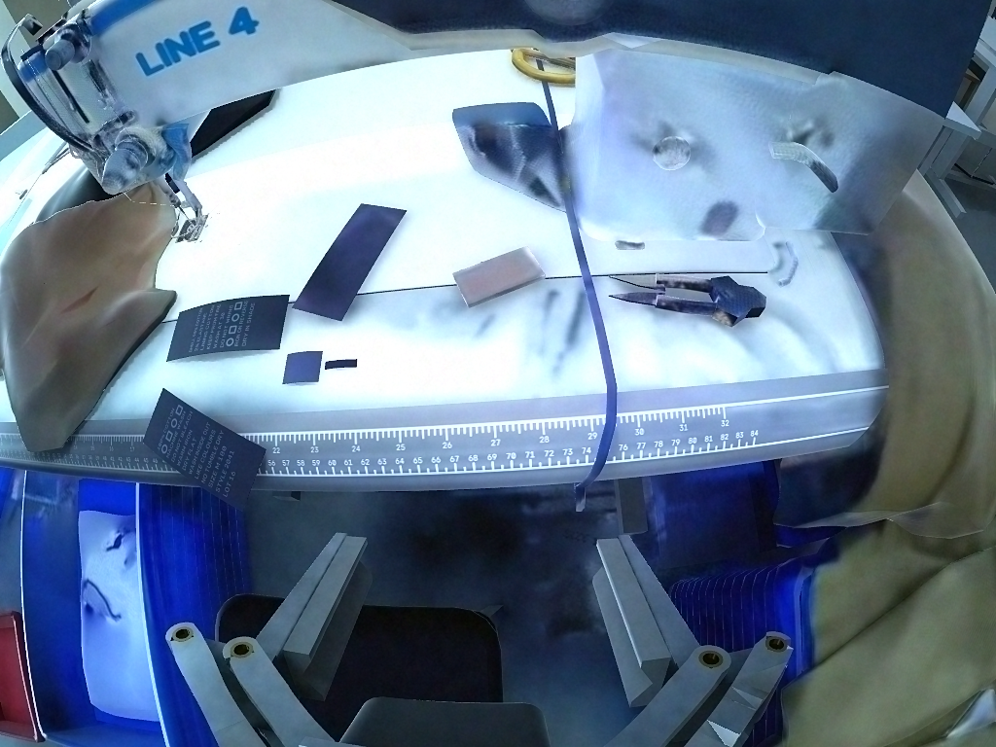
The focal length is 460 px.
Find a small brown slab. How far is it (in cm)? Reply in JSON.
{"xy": [519, 270], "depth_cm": 26.7}
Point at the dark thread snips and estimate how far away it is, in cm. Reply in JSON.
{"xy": [725, 302], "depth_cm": 24.2}
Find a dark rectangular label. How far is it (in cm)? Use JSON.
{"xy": [235, 462], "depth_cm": 23.3}
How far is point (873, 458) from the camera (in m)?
0.245
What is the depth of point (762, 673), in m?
0.076
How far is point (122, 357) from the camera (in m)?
0.263
